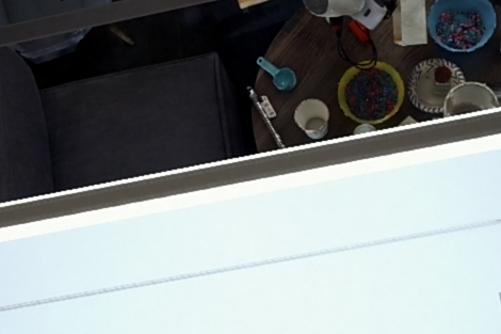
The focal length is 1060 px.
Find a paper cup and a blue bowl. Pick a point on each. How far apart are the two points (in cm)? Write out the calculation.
Paper cup: at (316, 111), depth ≈ 280.0 cm
Blue bowl: at (481, 6), depth ≈ 279.2 cm
Difference across the image ≈ 51.5 cm
Depth difference = 280.0 - 279.2 = 0.8 cm
Straight-line distance = √(difference across the image² + depth difference²) = √(51.5² + 0.8²) = 51.5 cm
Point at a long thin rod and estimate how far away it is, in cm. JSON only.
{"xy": [263, 104], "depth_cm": 287.6}
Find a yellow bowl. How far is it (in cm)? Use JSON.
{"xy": [343, 105], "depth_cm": 278.5}
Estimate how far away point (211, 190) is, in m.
1.117
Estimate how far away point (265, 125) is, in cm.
286.3
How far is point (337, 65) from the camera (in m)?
2.867
